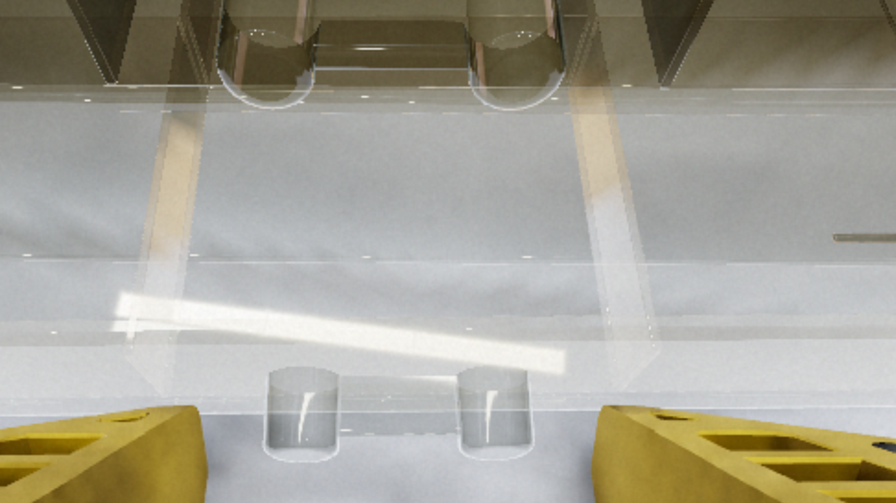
Q1. Tell me how much farther the gripper must advance to line up with the surface at (725, 409). (in inches) Digits only.
A1. 0.3

Q2. Determine the left-right offset of the surface at (725, 409) from the fingertips. (in inches) Digits only. Count right as positive.
A2. +2.1

Q3. Is the surface at (806, 422) less than 1 inch from the gripper's fingertips? (Y/N)
A3. N.

